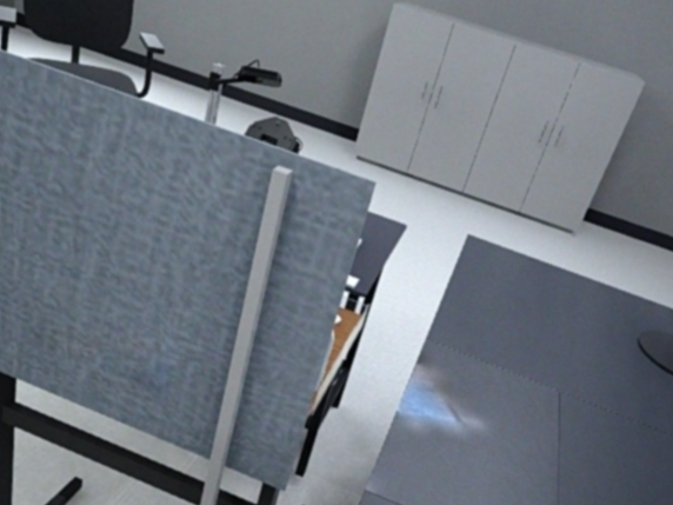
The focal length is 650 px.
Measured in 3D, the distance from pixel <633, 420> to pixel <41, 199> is 1.04 m.
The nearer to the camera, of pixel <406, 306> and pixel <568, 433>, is pixel <568, 433>.
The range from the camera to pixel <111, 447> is 1.15 m.
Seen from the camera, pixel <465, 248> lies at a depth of 1.64 m.
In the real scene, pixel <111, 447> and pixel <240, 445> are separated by 0.30 m, point to point.
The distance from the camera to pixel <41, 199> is 0.93 m.
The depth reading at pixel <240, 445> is 0.99 m.
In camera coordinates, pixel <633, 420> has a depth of 1.13 m.
